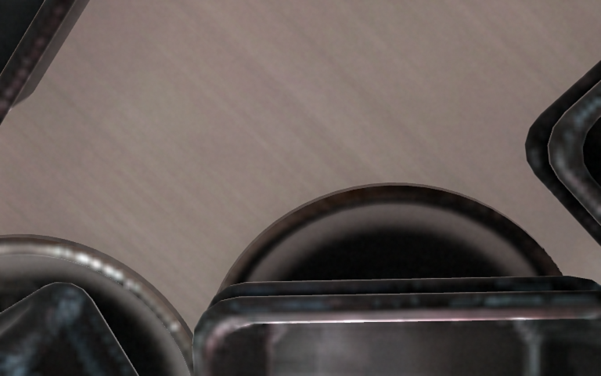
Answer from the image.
| estimated depth of pixel (357, 285) (centimeters) | 8 |
| pixel (353, 305) camera distance (centimeters) | 7 |
| distance from camera to pixel (296, 375) (centimeters) | 10 |
| depth of pixel (64, 332) (centimeters) | 10 |
